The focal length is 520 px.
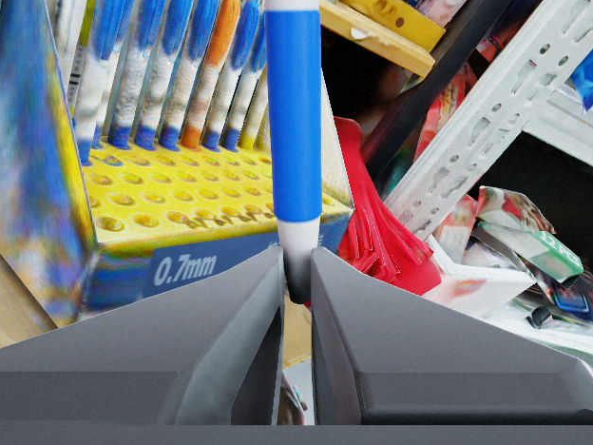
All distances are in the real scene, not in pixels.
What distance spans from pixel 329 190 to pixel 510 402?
292mm

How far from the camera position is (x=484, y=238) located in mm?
901

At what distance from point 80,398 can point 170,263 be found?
0.605 feet

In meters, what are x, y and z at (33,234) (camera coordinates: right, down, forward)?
(-0.105, 0.005, 0.212)

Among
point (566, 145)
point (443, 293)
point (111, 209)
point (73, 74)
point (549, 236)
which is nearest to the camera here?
point (111, 209)

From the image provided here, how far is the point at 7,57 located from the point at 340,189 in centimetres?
18.6

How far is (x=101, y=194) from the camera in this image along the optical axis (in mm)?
220

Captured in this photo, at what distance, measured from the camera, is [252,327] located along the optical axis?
0.221 ft

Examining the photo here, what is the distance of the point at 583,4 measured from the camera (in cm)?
50.5

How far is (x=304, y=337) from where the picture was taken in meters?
0.268

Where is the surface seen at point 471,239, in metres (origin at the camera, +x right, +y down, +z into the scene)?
(0.276, 0.026, 0.809)

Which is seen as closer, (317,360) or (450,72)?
(317,360)

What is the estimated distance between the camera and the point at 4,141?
220 millimetres

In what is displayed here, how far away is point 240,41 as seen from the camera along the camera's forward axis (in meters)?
0.297

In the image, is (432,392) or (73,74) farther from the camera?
(73,74)

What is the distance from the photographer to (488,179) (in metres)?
0.848

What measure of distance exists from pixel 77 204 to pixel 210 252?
0.063m
